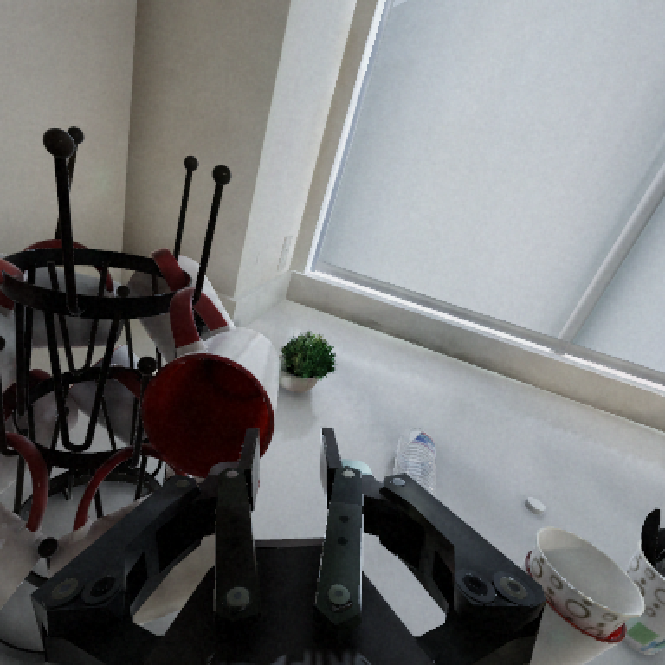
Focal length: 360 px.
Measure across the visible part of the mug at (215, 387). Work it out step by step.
Physical size ≈ 12.1 cm
Edges: (190, 474), (233, 327)
Size in pixels = √((233 − 190)² + (474 − 327)²) = 153 px
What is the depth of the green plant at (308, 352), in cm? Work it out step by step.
Physical size ≈ 12.7 cm
Edges: (308, 331), (308, 390)
Size in pixels = 390 − 331 = 59 px
Distance = focal length × physical size ÷ size in pixels = 360 × 12.7 ÷ 59 = 77.5 cm
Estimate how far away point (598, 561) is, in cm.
38.0
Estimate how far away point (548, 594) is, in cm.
35.1
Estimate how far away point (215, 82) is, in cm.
75.0
